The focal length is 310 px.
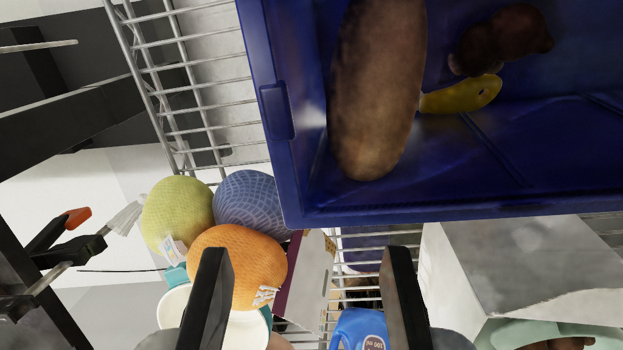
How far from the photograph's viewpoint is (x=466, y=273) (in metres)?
0.220

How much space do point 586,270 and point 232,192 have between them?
0.894 ft

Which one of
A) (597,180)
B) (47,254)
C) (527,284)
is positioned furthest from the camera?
(47,254)

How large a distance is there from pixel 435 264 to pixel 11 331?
55.2cm

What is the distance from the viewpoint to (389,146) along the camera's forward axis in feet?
0.566

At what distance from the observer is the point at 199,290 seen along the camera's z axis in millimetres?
91

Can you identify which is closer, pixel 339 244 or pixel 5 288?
pixel 5 288

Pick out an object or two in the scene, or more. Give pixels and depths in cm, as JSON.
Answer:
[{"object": "brown plush toy", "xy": [490, 53], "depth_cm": 21.1}, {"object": "yellow toy", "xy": [469, 96], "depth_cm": 24.0}]

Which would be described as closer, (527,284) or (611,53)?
(527,284)

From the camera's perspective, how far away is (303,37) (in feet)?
0.640

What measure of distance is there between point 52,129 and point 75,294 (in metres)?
1.395

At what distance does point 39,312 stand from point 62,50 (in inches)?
33.11

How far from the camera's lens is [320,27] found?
0.239 m

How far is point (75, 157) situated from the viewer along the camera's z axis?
1199 millimetres

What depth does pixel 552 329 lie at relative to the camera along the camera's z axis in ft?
0.622

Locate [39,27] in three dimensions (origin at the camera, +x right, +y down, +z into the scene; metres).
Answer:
(-0.773, -0.420, 0.893)

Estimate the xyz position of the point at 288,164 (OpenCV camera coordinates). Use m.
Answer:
(-0.012, -0.005, 0.154)

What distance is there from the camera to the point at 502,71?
243 millimetres
